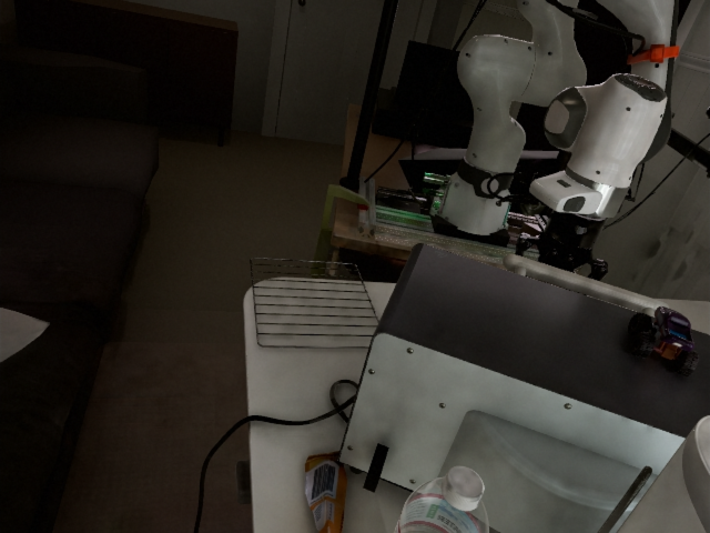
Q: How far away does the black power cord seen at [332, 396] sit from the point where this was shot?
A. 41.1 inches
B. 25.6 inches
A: B. 25.6 inches
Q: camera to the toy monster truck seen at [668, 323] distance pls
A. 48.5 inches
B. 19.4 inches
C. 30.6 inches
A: B. 19.4 inches
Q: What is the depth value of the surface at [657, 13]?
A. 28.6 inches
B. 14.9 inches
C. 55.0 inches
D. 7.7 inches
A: A. 28.6 inches
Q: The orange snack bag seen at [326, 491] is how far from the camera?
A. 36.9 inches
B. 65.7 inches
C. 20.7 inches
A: C. 20.7 inches
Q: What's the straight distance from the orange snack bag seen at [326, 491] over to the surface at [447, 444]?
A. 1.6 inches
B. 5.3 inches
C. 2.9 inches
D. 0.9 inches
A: B. 5.3 inches
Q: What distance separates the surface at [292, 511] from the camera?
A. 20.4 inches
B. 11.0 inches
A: A. 20.4 inches
